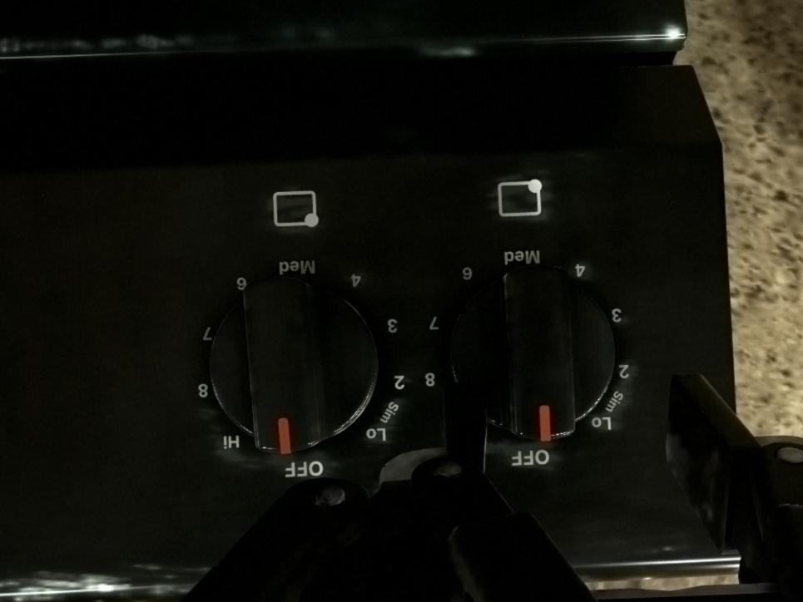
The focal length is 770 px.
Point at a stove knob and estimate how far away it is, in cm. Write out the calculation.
Position in the image: (263, 355)
Endpoints: (221, 324), (362, 412)
Size in the image = √((362 − 221)² + (412 − 324)²) = 166 px
Physical size ≈ 5.0 cm
Distance from the camera = focal length × physical size ÷ size in the image = 770 × 5.0 ÷ 166 = 23.2 cm
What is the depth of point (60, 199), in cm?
24.7
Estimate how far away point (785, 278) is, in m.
0.363
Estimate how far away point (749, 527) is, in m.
0.132
